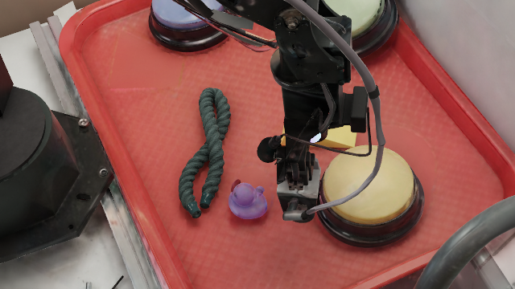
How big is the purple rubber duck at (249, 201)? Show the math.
Actual size ≈ 3.2 cm
Opposite edges: (229, 195), (267, 207)
Apparent size = √((267 − 229)² + (207 − 195)²) = 40 px
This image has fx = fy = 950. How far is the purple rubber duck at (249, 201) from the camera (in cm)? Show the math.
Distance = focal length × actual size / apparent size = 950 × 3.2 / 40 = 76.0 cm
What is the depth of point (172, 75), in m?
0.893
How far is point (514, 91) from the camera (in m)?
0.732
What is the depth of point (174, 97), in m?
0.875
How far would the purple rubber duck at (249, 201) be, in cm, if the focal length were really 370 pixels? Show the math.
Distance = focal length × actual size / apparent size = 370 × 3.2 / 40 = 29.6 cm
